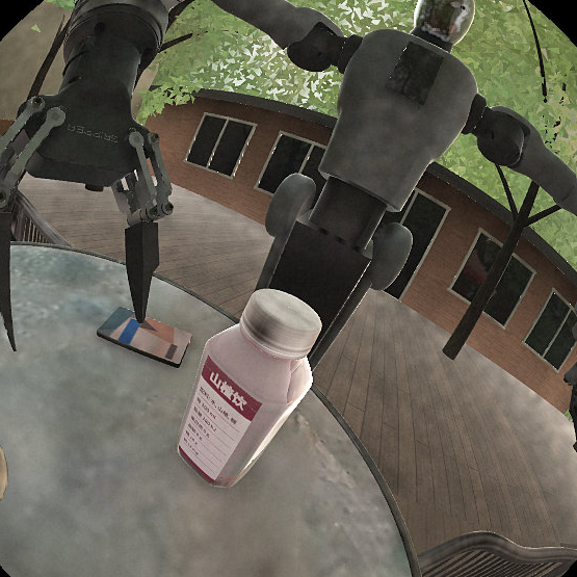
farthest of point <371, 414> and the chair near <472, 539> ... point <371, 414>
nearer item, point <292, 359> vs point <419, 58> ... point <292, 359>
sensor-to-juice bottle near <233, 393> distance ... 13cm
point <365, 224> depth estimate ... 45cm
